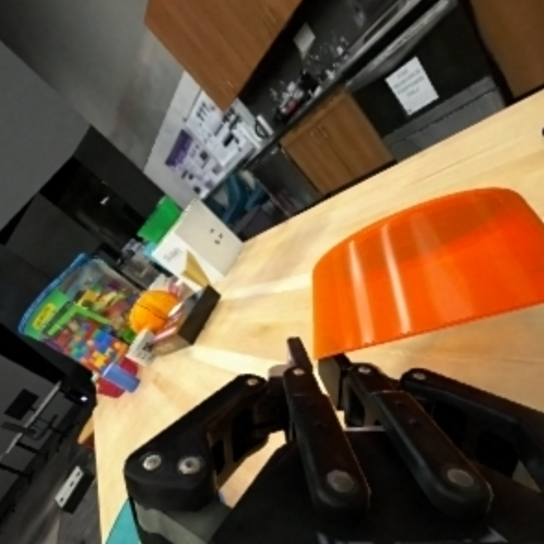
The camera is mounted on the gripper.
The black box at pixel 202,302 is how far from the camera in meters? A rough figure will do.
about 0.62 meters
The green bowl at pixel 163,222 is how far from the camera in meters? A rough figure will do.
about 0.74 meters
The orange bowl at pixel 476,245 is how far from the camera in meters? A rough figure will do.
about 0.12 meters
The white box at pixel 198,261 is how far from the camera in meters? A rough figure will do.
about 0.74 meters
